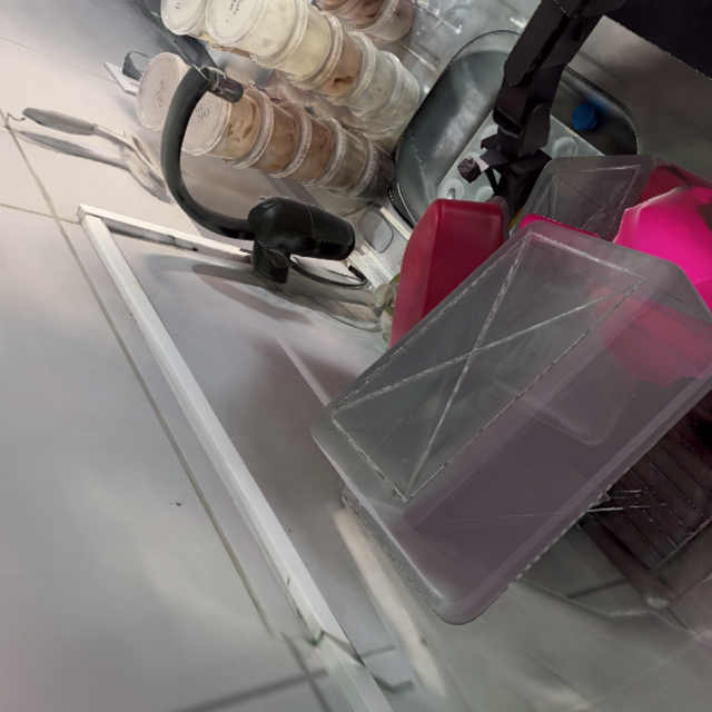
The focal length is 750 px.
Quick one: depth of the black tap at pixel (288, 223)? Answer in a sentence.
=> It's roughly 991 millimeters from the lens.
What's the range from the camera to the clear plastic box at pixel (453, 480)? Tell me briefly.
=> About 532 millimeters.
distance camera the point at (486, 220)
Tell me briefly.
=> 850 millimeters or so.
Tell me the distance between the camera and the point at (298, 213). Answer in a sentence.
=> It's 1003 millimeters away.
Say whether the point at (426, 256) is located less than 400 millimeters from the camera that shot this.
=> no
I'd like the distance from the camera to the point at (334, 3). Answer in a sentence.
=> It's 1251 millimeters away.
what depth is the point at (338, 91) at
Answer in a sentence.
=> It's about 1203 millimeters away.
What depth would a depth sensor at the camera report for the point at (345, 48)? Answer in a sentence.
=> I'd say 1149 millimeters.
